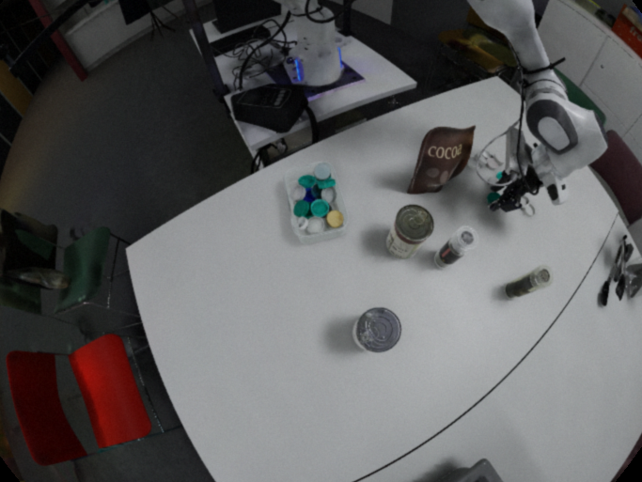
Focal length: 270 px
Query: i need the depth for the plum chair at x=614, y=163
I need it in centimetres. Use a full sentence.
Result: The plum chair at x=614, y=163 is at a depth of 74.5 cm.
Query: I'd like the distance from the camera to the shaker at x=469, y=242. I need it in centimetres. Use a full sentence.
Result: The shaker at x=469, y=242 is at a depth of 42.7 cm.
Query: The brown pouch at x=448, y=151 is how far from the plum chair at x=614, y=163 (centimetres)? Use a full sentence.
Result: Measured in 3D, the distance from the plum chair at x=614, y=163 to the brown pouch at x=448, y=151 is 129.3 cm.
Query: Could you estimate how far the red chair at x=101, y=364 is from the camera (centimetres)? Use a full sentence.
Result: The red chair at x=101, y=364 sits 74.6 cm from the camera.
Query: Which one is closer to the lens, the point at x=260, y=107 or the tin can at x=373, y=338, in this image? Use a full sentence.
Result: Looking at the point at x=260, y=107 and the tin can at x=373, y=338, what sits nearer the lens is the tin can at x=373, y=338.
